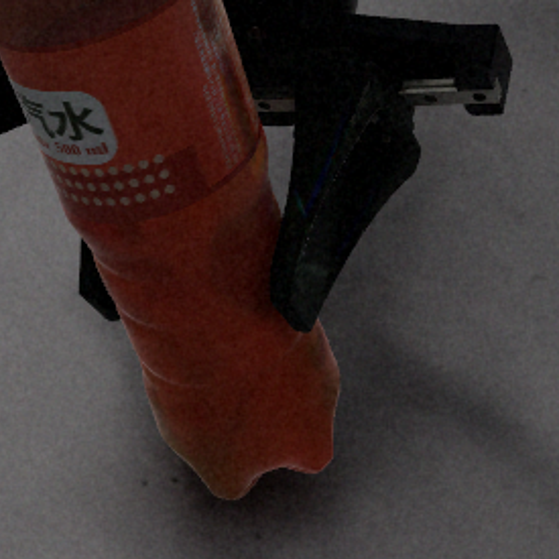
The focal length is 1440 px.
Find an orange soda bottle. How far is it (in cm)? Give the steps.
Pixel: (161, 240)
Endpoints: (93, 254), (274, 194)
Size in the image = √((274 − 93)² + (254 − 194)²) = 191 px
Real size ≈ 5.5 cm
Depth = focal length × real size ÷ size in the image = 1440 × 5.5 ÷ 191 = 41.5 cm
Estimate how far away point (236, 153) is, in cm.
39.3
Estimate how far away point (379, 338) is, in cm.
53.1
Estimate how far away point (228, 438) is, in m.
0.45
